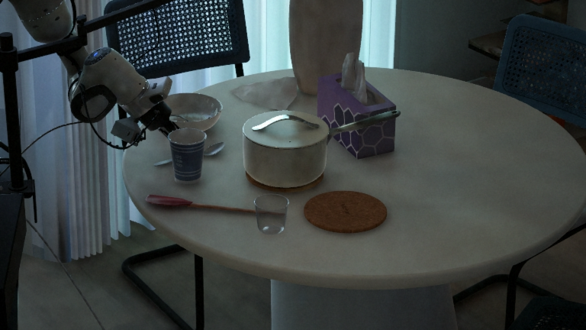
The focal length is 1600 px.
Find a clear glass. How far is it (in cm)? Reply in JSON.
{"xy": [275, 217], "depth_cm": 352.3}
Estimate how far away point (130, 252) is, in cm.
505.2
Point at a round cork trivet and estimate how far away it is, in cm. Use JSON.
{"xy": [370, 209], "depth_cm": 364.8}
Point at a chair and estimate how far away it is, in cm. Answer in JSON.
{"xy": [233, 7], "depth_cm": 475.4}
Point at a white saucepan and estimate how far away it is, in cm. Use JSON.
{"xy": [310, 161], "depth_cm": 370.2}
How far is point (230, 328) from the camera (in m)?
4.65
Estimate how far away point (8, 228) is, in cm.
336.5
